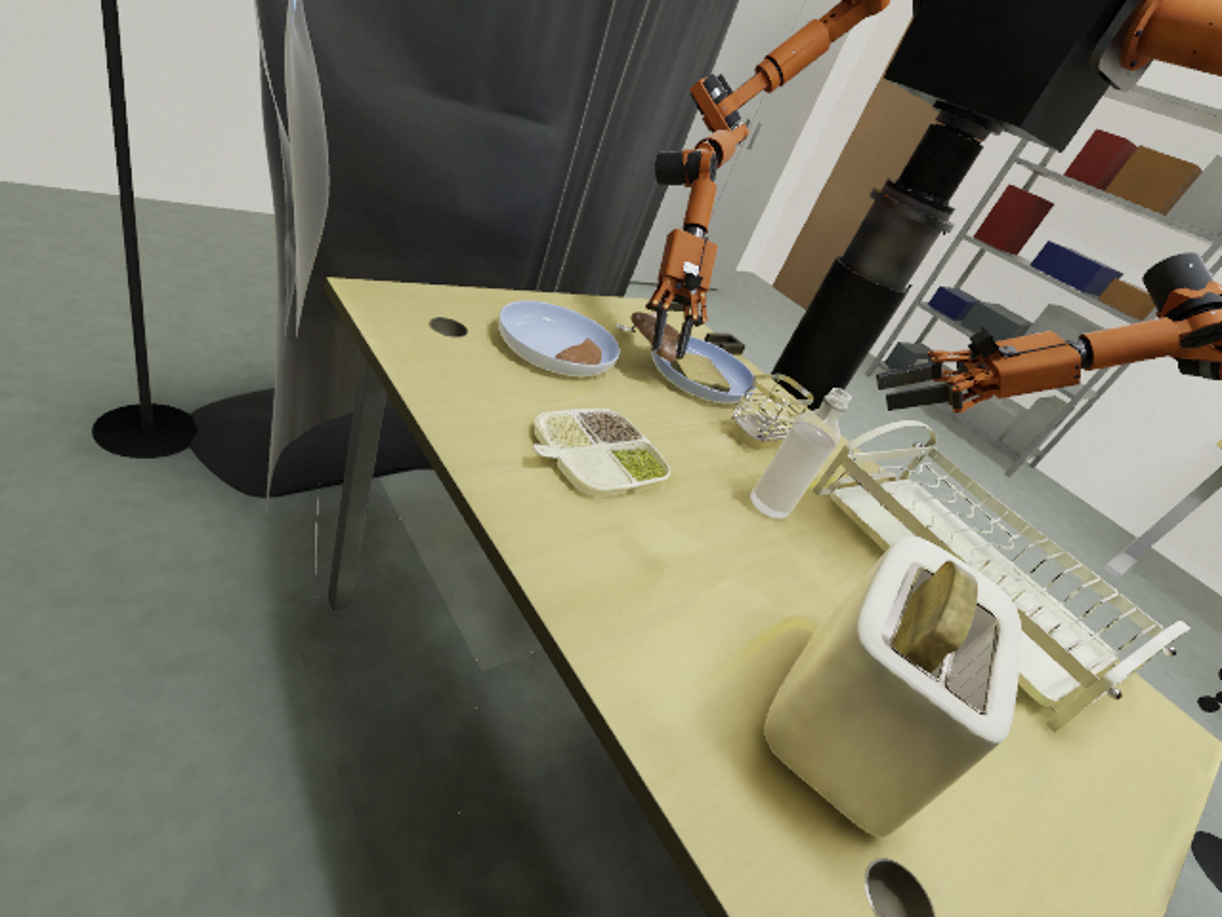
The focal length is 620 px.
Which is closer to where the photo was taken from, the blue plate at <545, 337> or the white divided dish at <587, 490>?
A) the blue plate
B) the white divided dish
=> B
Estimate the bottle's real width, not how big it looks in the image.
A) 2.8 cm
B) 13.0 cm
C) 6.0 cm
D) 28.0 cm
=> C
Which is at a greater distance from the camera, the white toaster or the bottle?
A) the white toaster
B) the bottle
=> B
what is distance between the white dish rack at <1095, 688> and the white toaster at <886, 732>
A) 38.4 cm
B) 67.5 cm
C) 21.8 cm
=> A
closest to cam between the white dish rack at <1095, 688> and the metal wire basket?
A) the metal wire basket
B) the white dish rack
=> B
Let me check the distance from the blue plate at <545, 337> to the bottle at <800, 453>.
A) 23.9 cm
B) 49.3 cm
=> B
